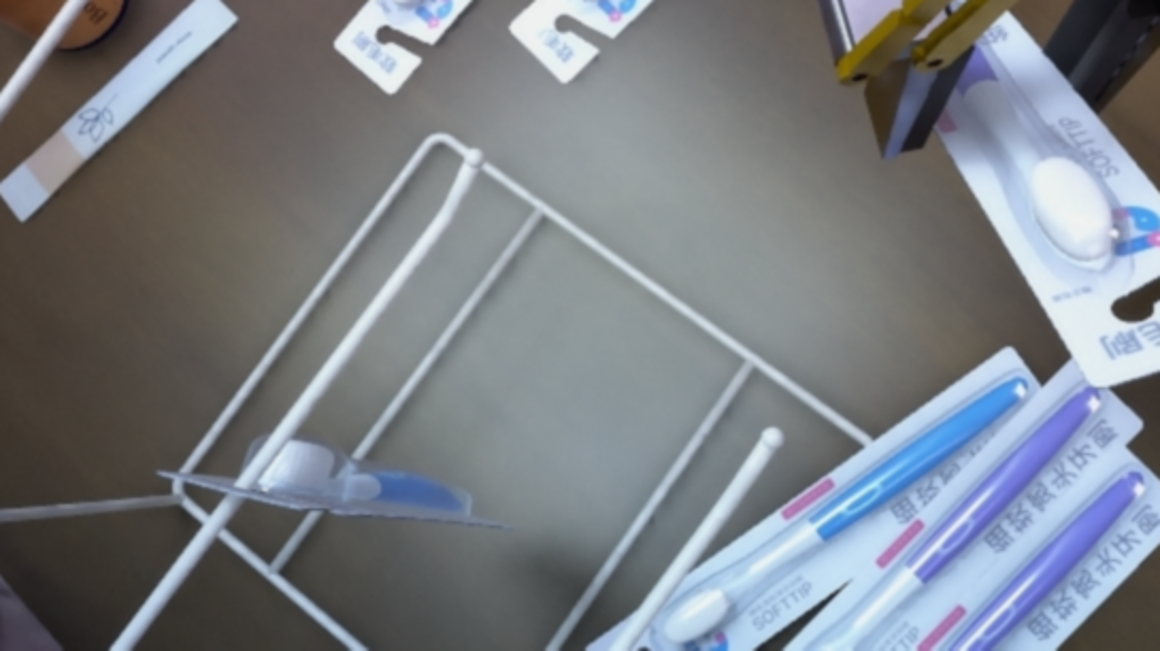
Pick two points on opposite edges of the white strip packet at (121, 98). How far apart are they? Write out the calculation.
True span ≈ 14.3 cm
Opposite edges: (8, 205), (223, 3)
Span in pixels = sqrt((223 - 8)^2 + (205 - 3)^2) = 295 px
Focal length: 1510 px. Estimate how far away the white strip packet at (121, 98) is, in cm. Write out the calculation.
Distance from the camera = focal length * true span / span in pixels = 1510 * 14.3 / 295 = 73.2 cm
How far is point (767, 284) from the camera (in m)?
0.671
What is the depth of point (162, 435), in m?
0.701
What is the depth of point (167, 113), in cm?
73.1
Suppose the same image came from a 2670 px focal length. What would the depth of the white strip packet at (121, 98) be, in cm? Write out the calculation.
Distance from the camera = focal length * true span / span in pixels = 2670 * 14.3 / 295 = 129.4 cm
